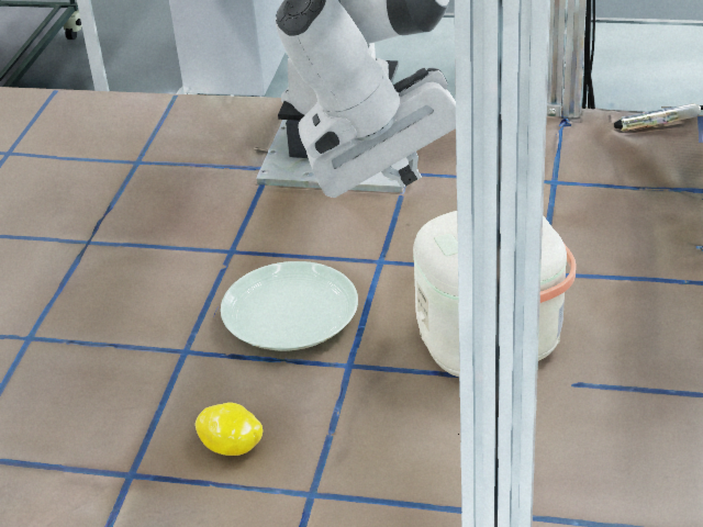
Operator: is pixel (101,235) further away than 1 m from cam
Robot: yep
Operator: is pixel (123,326) further away than 4 m from cam
Robot: nope
Operator: is the pale green plate at (254,314) further away than 1.1 m from cam
Robot: yep
Operator: is the yellow fruit at (222,421) further away than 0.9 m from cam
Robot: yep
Operator: is pixel (211,172) further away than 1 m from cam
Robot: yep
Operator: is pixel (232,316) further away than 2.6 m from cam
Robot: nope
Operator: Give me the range from the camera to pixel (250,223). Round it.
Robot: 2.0 m
